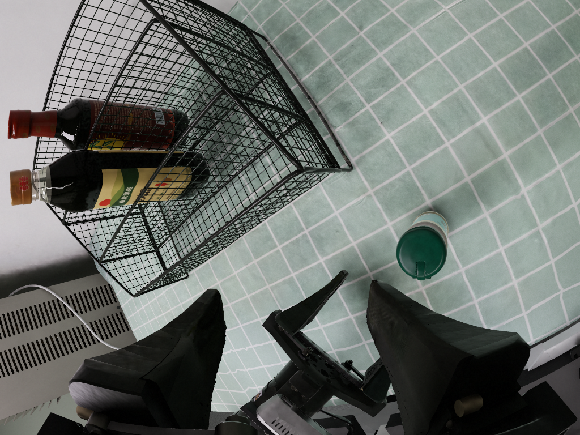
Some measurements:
<question>The black wire rack located at column 304, row 116 vs pixel column 274, row 3: is the first one nearer the camera? (Y/N)</question>
<answer>Y.</answer>
<question>The dark vinegar bottle located at column 110, row 171 vs pixel column 476, row 425: is the first one nearer the camera? (Y/N)</question>
<answer>N.</answer>
<question>Pixel column 301, row 107 vs pixel column 19, row 232: is the first one nearer the camera? (Y/N)</question>
<answer>Y.</answer>
<question>What's the distance from my viewpoint to pixel column 320, row 232? Roughly is fine. Say it as you would aloud.</question>
<answer>Thirty-three centimetres.</answer>
<question>depth from camera for pixel column 2, row 128
Roughly is fine. Say it as you would aloud.</question>
<answer>Twenty-six centimetres.</answer>
<question>Any idea how far the black wire rack located at column 304, row 116 is from the dark vinegar bottle located at column 110, row 171? Roughly is fine. Say it as you would aloud.</question>
<answer>Twenty centimetres.</answer>
<question>Could you estimate how far pixel column 333, row 97 is from the camera? Roughly is fine. Say it as you would aloud.</question>
<answer>Twenty-nine centimetres.</answer>
<question>Let me check the distance from pixel column 274, row 3 to pixel column 19, row 232. Roughly is fine. Say it as you would aloud.</question>
<answer>Seventy-eight centimetres.</answer>
